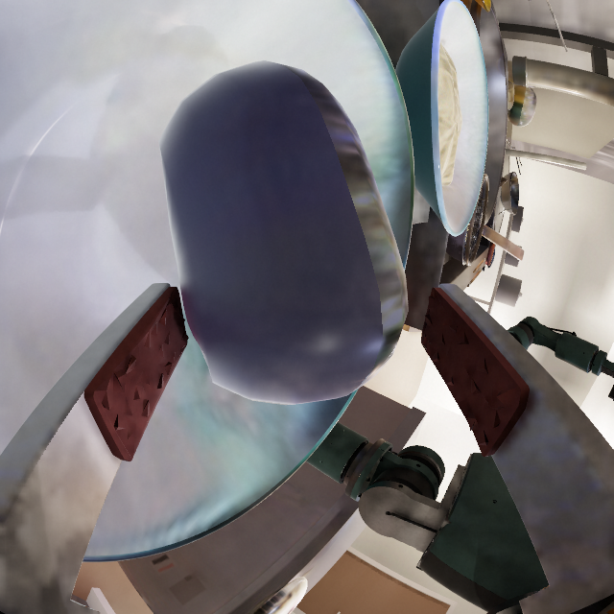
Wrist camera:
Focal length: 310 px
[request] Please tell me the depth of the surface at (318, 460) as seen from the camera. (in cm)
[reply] 50.2cm
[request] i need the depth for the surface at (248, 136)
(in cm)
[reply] 4.9cm
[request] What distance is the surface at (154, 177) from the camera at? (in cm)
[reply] 11.1cm
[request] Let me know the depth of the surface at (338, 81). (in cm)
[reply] 10.7cm
